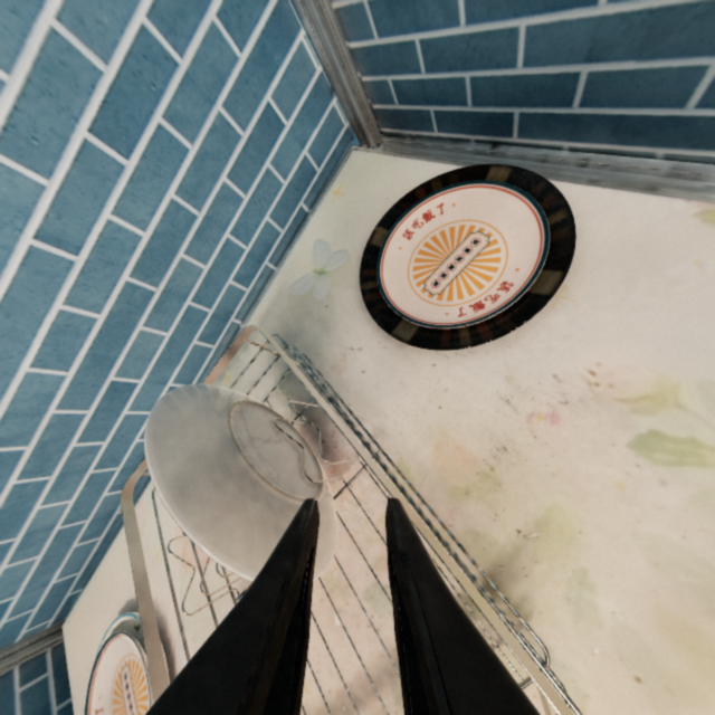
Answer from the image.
How far away from the viewer does the metal wire dish rack at x=543, y=684 sit?
129 mm
Which is the closer of the two, the dark rimmed plate at x=566, y=227 or point x=136, y=647?
The dark rimmed plate at x=566, y=227
What's the spatial distance between the dark rimmed plate at x=566, y=227 and the white plate at x=447, y=283?
116 mm
Give me the range from the camera to point x=374, y=60.
360 mm
